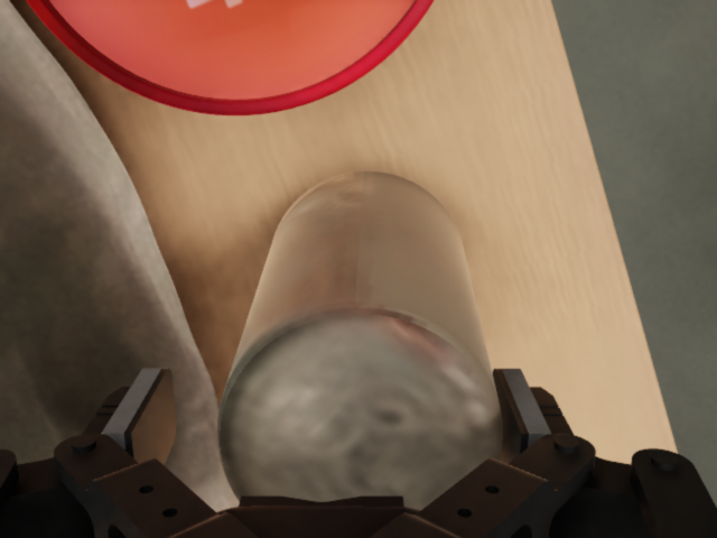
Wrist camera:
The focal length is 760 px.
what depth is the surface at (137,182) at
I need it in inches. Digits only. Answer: 10.8
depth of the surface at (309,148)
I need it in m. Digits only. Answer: 0.271
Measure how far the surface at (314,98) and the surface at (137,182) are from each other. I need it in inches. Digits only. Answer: 5.1
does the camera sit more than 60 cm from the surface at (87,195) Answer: no
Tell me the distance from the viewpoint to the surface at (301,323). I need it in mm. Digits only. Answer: 172
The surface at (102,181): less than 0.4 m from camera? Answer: yes
